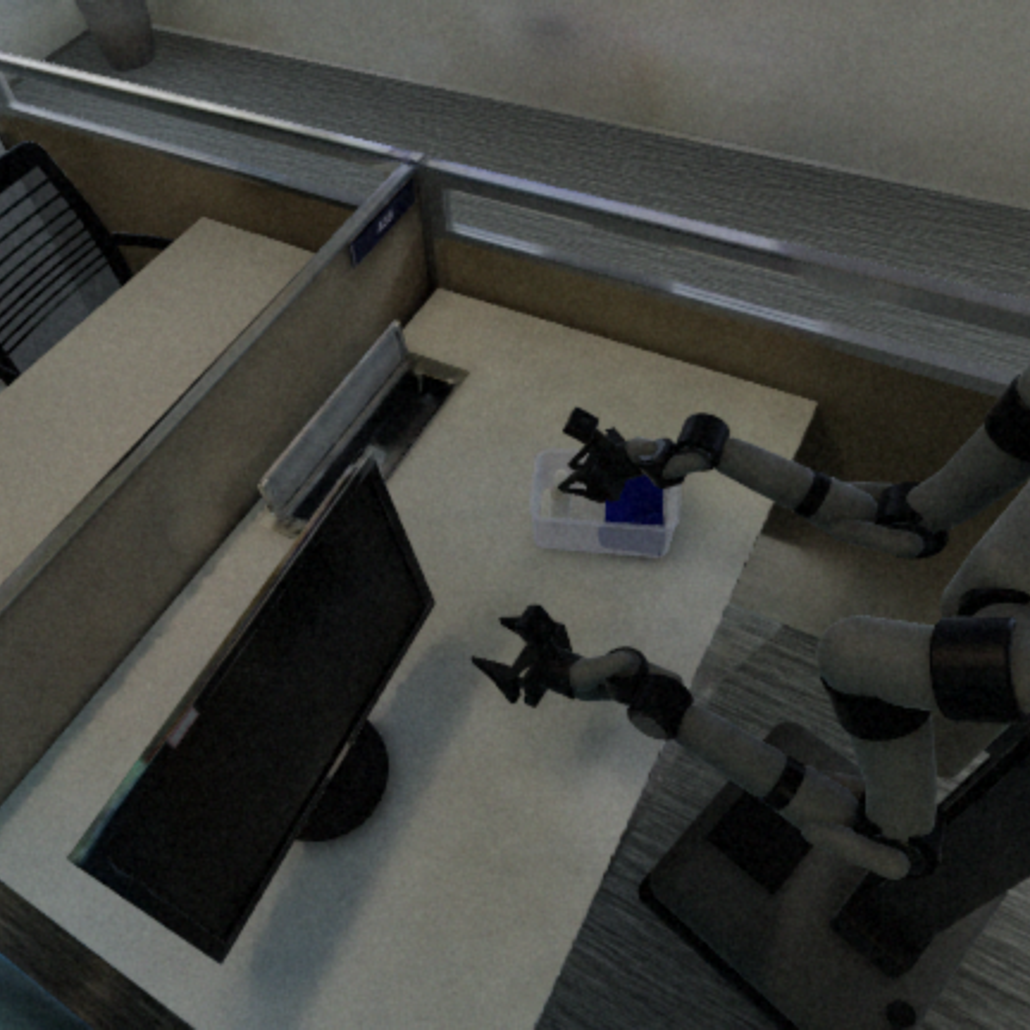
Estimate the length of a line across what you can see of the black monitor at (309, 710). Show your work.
Real size ≈ 56.4 cm
Edges: (157, 921), (417, 561)
Apparent size = √((417 − 157)² + (921 − 561)²) = 444 px
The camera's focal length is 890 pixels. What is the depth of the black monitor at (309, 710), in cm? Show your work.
Depth = focal length × real size / apparent size = 890 × 56.4 / 444 = 113.1 cm
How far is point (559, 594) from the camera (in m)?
1.452
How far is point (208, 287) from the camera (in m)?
2.041
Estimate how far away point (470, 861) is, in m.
1.219
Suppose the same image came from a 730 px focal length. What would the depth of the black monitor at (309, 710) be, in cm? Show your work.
Depth = focal length × real size / apparent size = 730 × 56.4 / 444 = 92.7 cm
